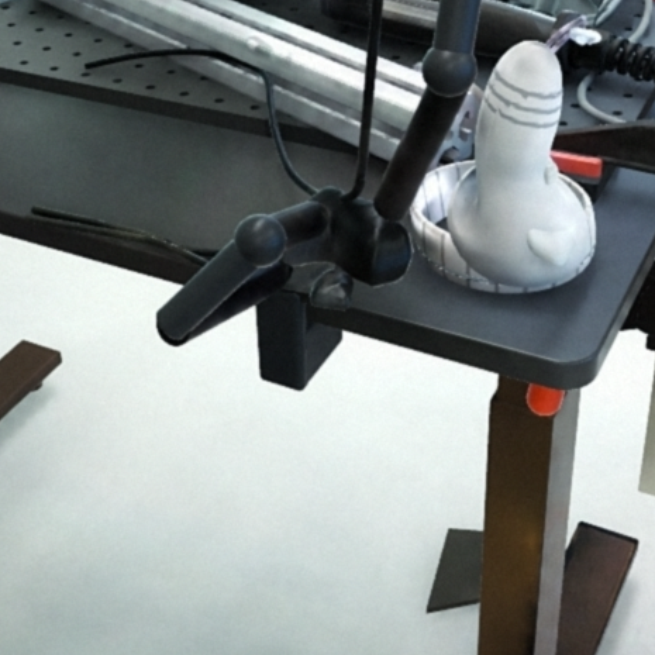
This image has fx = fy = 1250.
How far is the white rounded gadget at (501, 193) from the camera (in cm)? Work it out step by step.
Actual size ≈ 11.3 cm
Opposite edges: (497, 63), (505, 292)
Size in pixels = sqrt((505 - 497)^2 + (292 - 63)^2) = 229 px
Depth = focal length * actual size / size in pixels = 1250 * 11.3 / 229 = 61.7 cm
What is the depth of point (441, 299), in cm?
60.2
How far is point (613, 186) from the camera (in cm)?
68.7
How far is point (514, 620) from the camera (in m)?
1.01
